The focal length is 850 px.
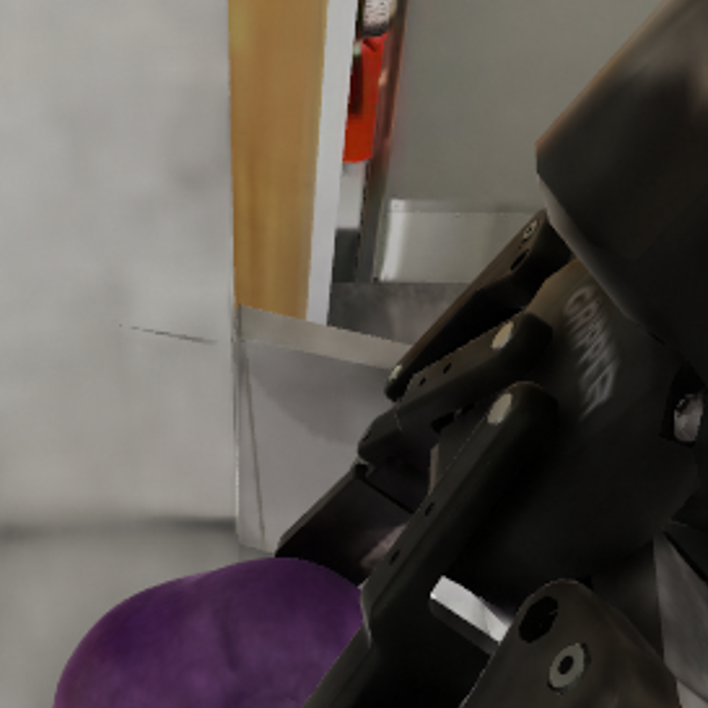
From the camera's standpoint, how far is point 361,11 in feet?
5.120

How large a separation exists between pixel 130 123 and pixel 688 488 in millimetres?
152

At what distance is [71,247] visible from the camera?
21.8cm

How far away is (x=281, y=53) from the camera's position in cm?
114.3

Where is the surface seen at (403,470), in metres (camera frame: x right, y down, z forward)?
(0.010, 0.027, 0.198)

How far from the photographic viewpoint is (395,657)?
0.125 metres

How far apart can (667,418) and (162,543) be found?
0.208 metres

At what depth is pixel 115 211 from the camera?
8.44 inches

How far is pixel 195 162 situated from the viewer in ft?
0.695

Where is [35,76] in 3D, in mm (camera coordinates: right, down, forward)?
(-75, -64, 190)

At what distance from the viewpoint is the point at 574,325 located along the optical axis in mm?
147

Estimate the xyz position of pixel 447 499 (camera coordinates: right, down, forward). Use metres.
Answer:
(0.013, 0.021, 0.127)

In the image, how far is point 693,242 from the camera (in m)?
0.100

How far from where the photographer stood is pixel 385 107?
5.869 ft
